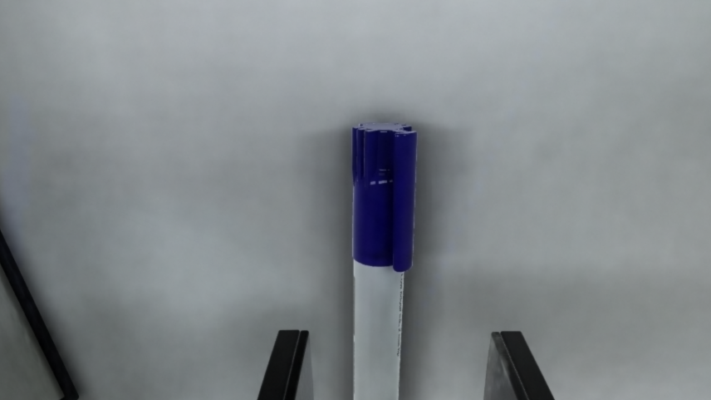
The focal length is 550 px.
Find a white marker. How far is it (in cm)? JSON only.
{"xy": [370, 352], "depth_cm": 16.7}
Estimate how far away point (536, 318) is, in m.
0.181
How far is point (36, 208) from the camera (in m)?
0.167
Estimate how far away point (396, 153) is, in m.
0.139
